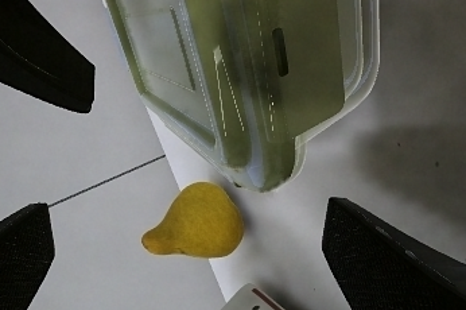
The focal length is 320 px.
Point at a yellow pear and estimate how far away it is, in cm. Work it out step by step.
Location: (204, 228)
Opposite edges: (169, 206), (226, 256)
Apparent size = √((226 - 169)² + (256 - 206)²) = 76 px
True size ≈ 6.8 cm
Depth = focal length × true size / apparent size = 320 × 6.8 / 76 = 28.6 cm
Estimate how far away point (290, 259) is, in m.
0.245
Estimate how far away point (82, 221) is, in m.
0.534
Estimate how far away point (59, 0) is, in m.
0.532
